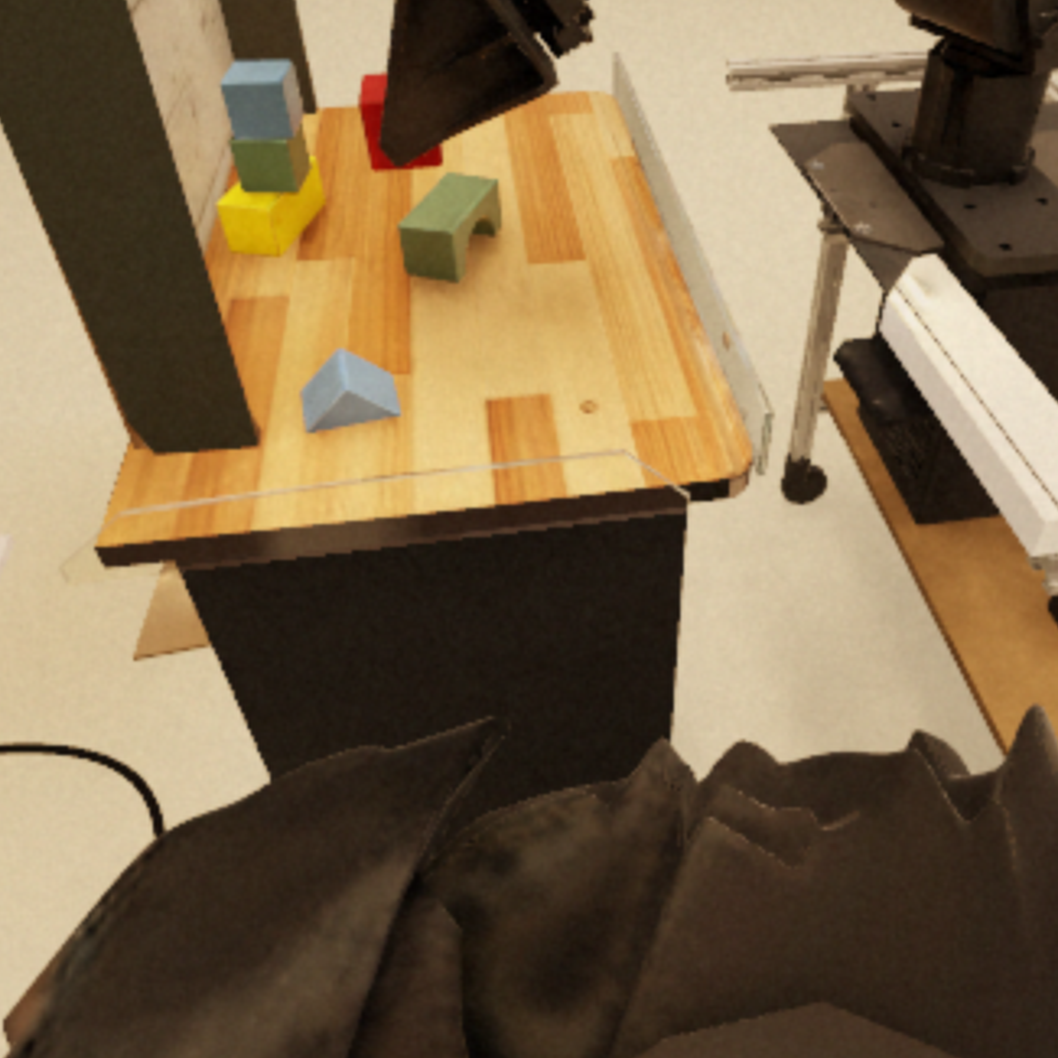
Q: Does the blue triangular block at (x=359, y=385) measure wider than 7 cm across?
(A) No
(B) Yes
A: A
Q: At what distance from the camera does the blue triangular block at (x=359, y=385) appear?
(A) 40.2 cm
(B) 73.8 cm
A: A
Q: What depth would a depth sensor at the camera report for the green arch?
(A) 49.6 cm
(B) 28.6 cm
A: A
